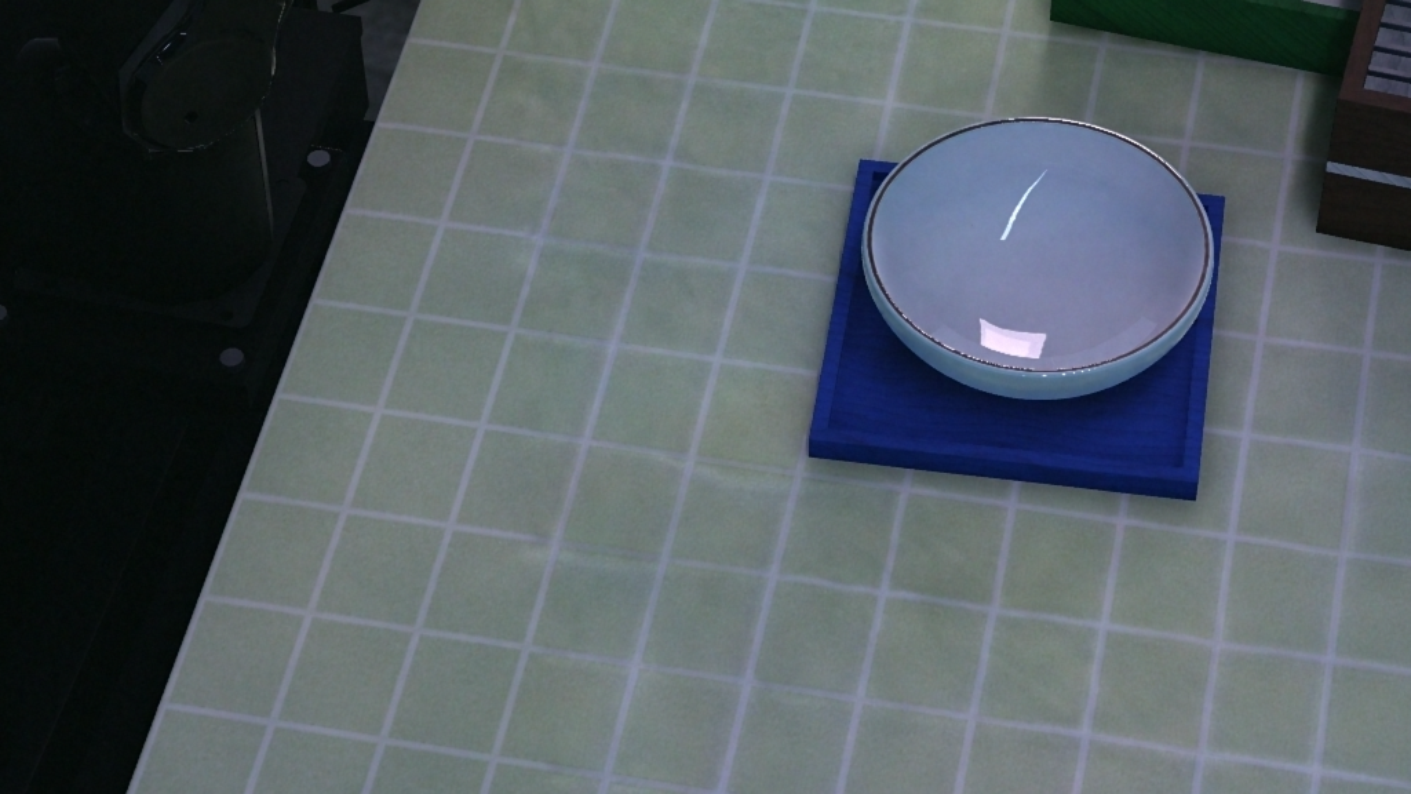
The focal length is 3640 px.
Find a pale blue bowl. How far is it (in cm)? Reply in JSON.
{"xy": [1057, 292], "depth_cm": 135.3}
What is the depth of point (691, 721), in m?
1.247
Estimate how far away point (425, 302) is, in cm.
137.1
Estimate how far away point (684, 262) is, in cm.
138.1
